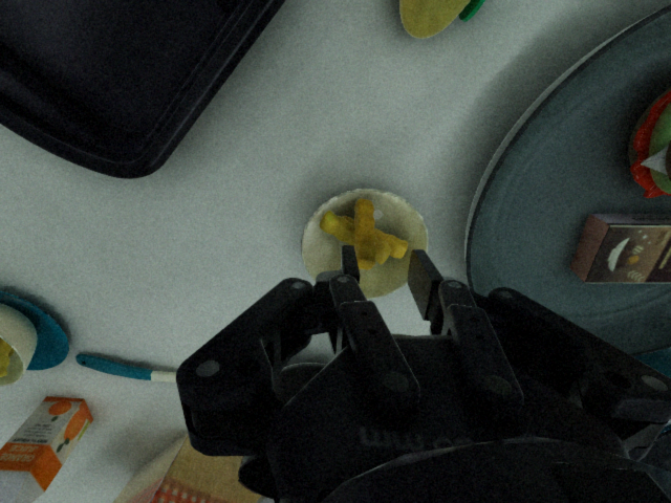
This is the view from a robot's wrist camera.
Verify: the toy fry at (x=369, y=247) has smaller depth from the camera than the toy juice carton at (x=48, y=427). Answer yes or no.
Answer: yes
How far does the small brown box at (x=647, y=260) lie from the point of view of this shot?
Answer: roughly 22.1 cm
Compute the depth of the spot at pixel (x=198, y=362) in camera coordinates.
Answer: roughly 8.3 cm
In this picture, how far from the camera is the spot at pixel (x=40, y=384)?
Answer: roughly 32.6 cm
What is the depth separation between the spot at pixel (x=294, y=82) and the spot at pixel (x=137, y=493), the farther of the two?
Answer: roughly 15.4 cm
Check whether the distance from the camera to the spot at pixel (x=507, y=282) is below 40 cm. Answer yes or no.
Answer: yes
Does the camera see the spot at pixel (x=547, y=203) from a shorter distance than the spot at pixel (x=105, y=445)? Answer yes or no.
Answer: yes
